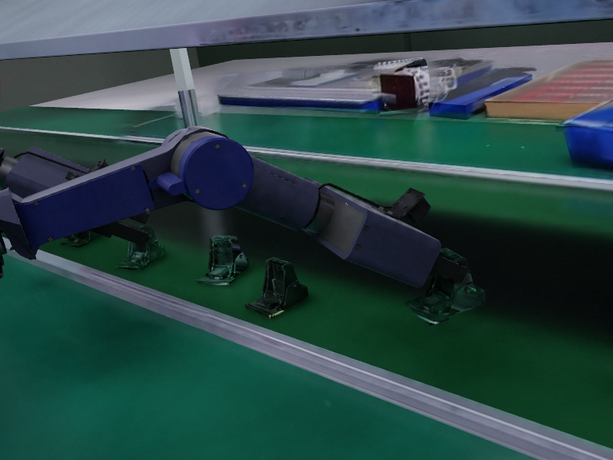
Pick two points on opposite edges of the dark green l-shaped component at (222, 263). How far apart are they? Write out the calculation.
Actual size ~ 7.3 cm
Endpoints: (220, 284), (226, 235)
Size in pixels = sqrt((226 - 220)**2 + (284 - 235)**2) = 49 px
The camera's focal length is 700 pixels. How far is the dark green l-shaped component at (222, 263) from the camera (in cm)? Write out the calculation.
Depth = focal length * actual size / size in pixels = 700 * 7.3 / 49 = 104.3 cm
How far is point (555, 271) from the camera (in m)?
0.88
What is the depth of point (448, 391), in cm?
66.7
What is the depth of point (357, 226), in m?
0.59
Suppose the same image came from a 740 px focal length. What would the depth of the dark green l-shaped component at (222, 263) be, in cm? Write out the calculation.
Depth = focal length * actual size / size in pixels = 740 * 7.3 / 49 = 110.2 cm
